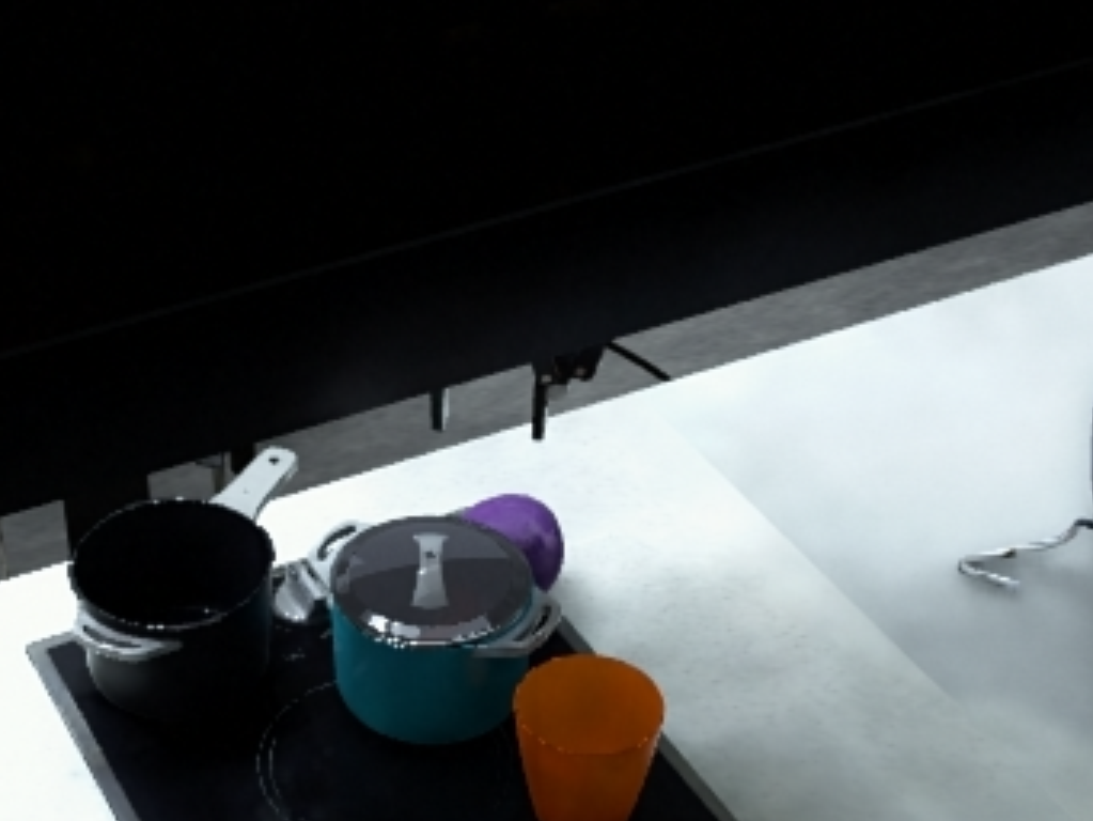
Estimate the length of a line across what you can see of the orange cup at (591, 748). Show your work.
True span ~ 6.9 cm
Edges: (519, 748), (653, 748)
Span in pixels = 653 - 519 = 134 px
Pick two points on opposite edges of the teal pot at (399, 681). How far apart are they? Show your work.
True span ~ 10.7 cm
Edges: (336, 674), (528, 659)
Span in pixels = sqrt((528 - 336)**2 + (674 - 659)**2) = 193 px
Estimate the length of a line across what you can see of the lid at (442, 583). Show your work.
True span ~ 11.0 cm
Edges: (330, 583), (531, 583)
Span in pixels = 531 - 330 = 201 px
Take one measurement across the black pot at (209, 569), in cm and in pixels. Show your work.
True span ~ 11.8 cm
Edges: (71, 562), (272, 592)
Span in pixels = sqrt((272 - 71)**2 + (592 - 562)**2) = 203 px
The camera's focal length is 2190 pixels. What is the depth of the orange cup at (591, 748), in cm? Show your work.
Depth = focal length * true span / span in pixels = 2190 * 6.9 / 134 = 112.8 cm
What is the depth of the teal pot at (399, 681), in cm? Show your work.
Depth = focal length * true span / span in pixels = 2190 * 10.7 / 193 = 121.4 cm
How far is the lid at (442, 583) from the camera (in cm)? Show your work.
Depth = focal length * true span / span in pixels = 2190 * 11.0 / 201 = 119.9 cm
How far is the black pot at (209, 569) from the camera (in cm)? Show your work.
Depth = focal length * true span / span in pixels = 2190 * 11.8 / 203 = 127.3 cm
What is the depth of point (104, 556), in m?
1.280
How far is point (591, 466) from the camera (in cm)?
143.7
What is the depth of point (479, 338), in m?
0.564
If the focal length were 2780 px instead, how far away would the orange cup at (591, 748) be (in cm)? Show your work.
Depth = focal length * true span / span in pixels = 2780 * 6.9 / 134 = 143.1 cm
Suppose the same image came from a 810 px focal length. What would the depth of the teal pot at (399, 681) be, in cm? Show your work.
Depth = focal length * true span / span in pixels = 810 * 10.7 / 193 = 44.9 cm
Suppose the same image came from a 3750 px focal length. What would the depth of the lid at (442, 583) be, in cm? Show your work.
Depth = focal length * true span / span in pixels = 3750 * 11.0 / 201 = 205.2 cm
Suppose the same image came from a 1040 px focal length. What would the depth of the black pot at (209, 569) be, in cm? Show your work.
Depth = focal length * true span / span in pixels = 1040 * 11.8 / 203 = 60.5 cm
